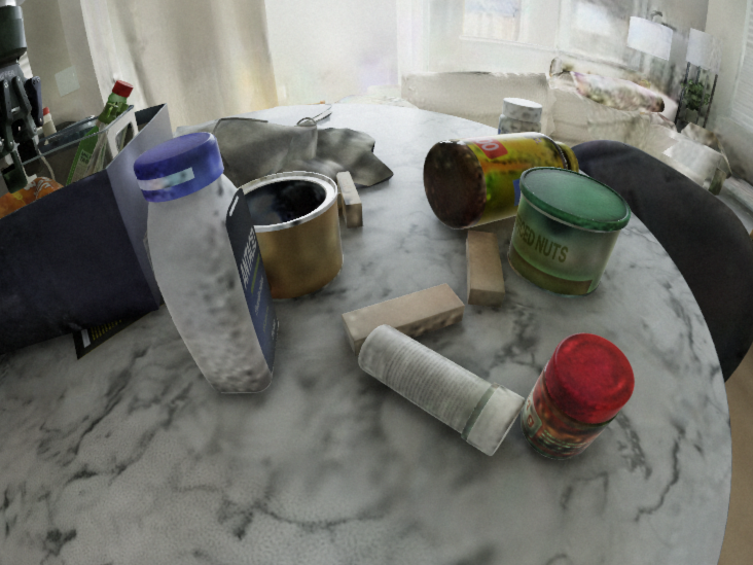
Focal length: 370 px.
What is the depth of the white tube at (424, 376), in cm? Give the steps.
Physical size ≈ 2.8 cm
Opposite edges: (410, 400), (438, 354)
Size in pixels = √((438 - 410)² + (400 - 354)²) = 54 px
Depth = focal length · physical size / size in pixels = 370 · 2.8 / 54 = 19.2 cm
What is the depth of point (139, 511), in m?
0.150
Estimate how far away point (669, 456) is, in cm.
15.3
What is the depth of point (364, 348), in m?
0.194
